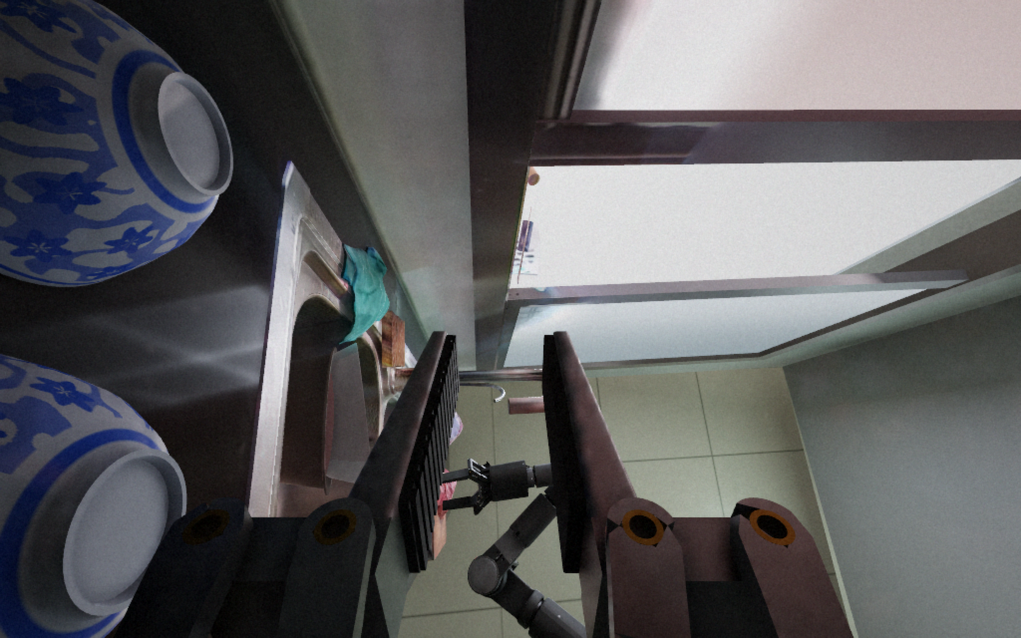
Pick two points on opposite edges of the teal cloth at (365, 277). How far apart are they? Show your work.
True size ~ 13.3 cm
Endpoints: (363, 332), (367, 246)
Size in pixels = sqrt((367 - 363)**2 + (332 - 246)**2) = 86 px
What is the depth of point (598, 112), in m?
0.449
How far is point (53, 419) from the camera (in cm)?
11.5
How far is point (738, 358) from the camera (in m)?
1.813
